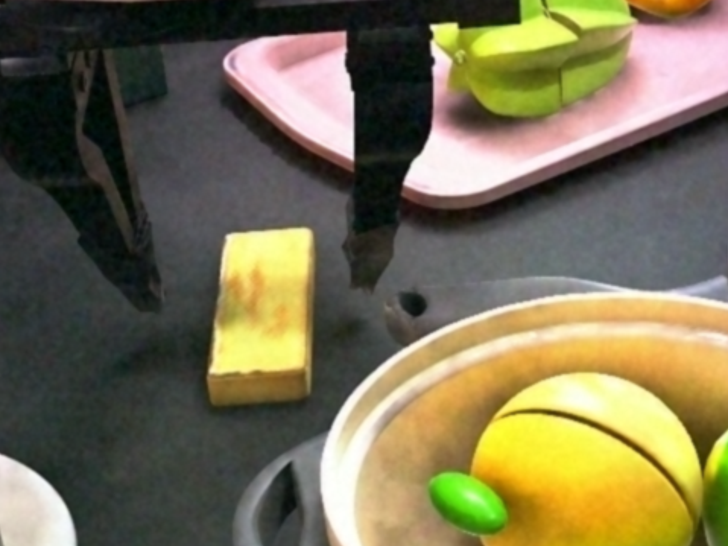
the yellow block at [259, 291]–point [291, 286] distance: 0.009 meters
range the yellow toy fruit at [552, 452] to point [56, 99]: 0.161 meters
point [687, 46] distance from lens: 0.636 meters
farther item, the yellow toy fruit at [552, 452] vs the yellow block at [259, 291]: The yellow block
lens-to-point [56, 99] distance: 0.448 meters
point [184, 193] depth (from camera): 0.583 meters
